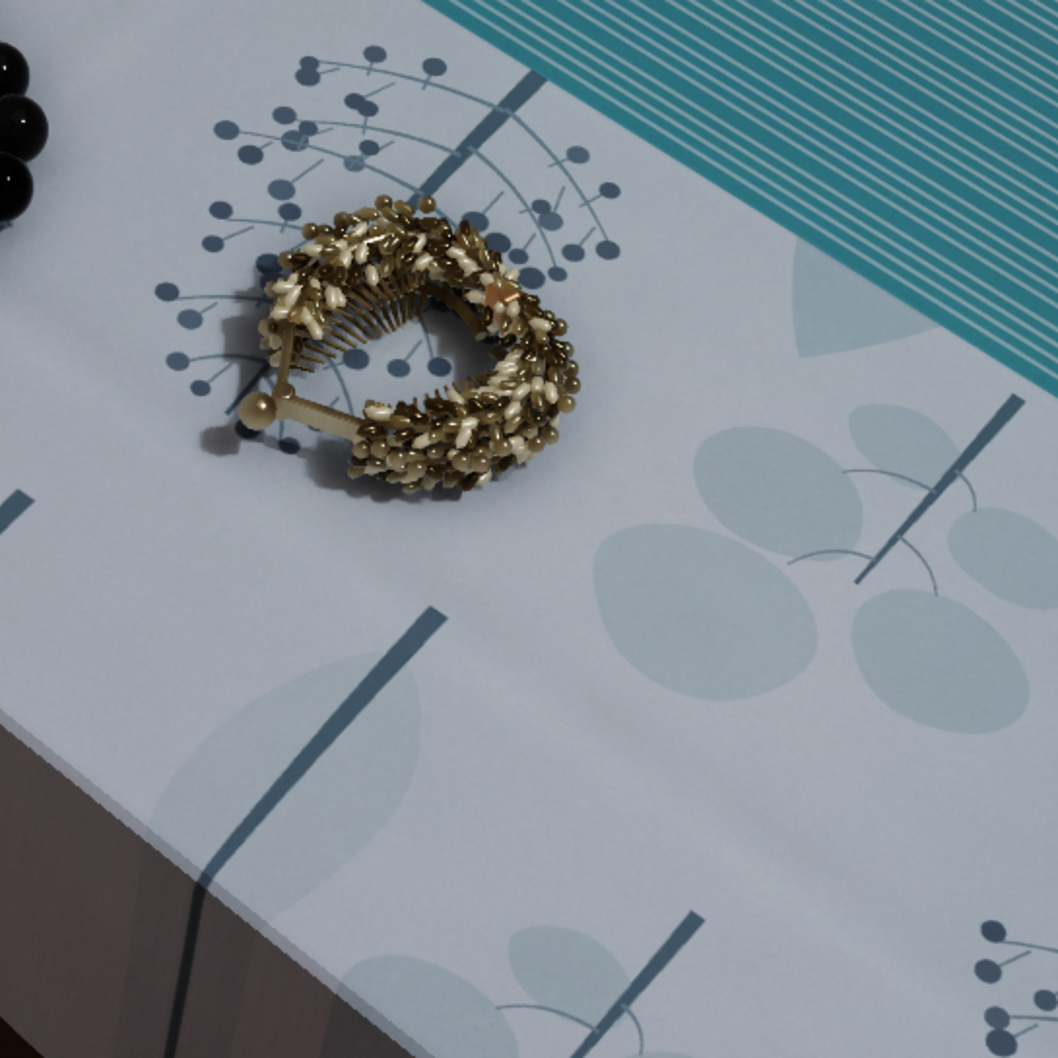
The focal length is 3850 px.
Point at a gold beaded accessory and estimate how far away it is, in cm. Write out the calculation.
Pixel: (536, 352)
Endpoints: (270, 305), (576, 402)
Apparent span = sqrt((576 - 270)^2 + (402 - 305)^2) = 321 px
Real span: about 6.7 cm
Depth = focal length * real span / apparent span = 3850 * 6.7 / 321 = 80.4 cm
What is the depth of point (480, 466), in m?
0.786
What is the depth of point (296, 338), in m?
0.807
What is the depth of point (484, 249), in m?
0.810
